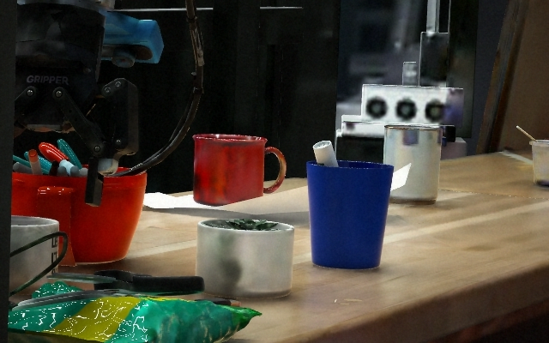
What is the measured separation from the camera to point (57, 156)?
5.961ft

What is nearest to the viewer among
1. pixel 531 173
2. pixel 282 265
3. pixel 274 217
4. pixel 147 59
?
pixel 282 265

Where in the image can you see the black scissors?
(145, 285)

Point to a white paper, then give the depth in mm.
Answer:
(282, 201), 2161 mm

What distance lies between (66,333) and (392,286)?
560 mm

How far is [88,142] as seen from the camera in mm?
1587

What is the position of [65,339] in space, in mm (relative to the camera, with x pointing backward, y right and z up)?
(-1177, -126, -101)

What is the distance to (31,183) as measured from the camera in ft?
5.608

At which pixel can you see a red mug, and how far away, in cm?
[223, 174], 226.3 cm

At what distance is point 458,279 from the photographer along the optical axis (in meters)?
1.758

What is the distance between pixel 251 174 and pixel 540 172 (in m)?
0.657

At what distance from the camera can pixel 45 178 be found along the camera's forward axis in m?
1.705

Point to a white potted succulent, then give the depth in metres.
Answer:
[255,266], 1.573 metres

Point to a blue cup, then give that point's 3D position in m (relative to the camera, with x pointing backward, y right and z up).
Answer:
[336, 213], at (-1.775, 0.057, -0.038)

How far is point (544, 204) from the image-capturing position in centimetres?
251.5

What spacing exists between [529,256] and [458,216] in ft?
1.208

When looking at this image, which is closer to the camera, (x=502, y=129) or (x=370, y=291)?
(x=370, y=291)

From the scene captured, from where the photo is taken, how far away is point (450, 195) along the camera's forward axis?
258.9 cm

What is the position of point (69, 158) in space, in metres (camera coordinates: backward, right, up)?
(-1.825, -0.192, 0.012)

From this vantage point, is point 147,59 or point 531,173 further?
point 531,173

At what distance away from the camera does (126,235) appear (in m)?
1.751

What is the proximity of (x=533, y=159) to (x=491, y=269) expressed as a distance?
98.8 centimetres
